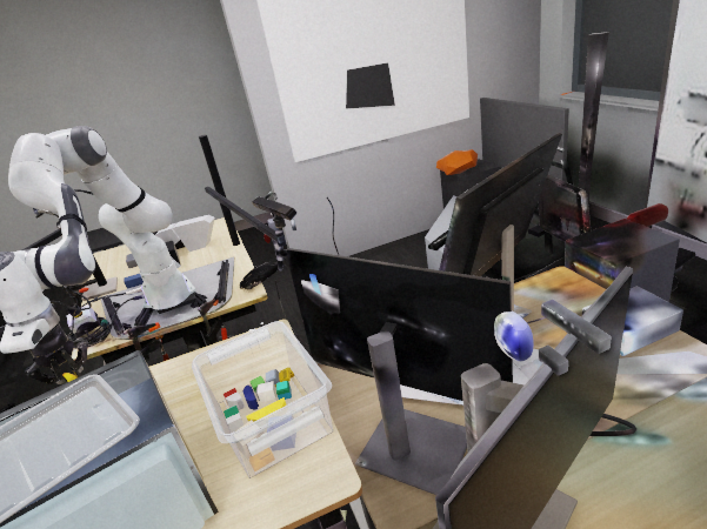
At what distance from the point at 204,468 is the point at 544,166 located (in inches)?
52.18

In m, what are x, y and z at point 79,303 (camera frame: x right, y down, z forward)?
(-1.135, 0.167, 1.959)

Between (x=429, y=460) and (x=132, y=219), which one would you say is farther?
(x=132, y=219)

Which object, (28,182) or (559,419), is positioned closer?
(559,419)

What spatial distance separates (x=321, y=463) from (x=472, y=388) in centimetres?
39.7

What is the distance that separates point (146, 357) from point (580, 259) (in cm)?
162.3

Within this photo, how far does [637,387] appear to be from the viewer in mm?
1199

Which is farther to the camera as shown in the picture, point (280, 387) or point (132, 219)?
point (132, 219)

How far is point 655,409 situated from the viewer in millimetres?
1133

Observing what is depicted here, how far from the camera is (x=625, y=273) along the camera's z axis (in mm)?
853

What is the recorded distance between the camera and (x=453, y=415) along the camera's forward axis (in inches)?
48.15

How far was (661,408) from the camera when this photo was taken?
3.718 ft

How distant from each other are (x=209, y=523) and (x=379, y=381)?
42.8 cm

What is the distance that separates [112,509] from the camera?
748 mm

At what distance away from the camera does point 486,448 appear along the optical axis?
58.0 centimetres

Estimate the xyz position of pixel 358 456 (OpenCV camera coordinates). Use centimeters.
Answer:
(1.3, 48.6, 116.2)

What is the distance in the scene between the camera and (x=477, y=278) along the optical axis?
2.892 ft

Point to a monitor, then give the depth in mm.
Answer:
(398, 337), 1015 mm
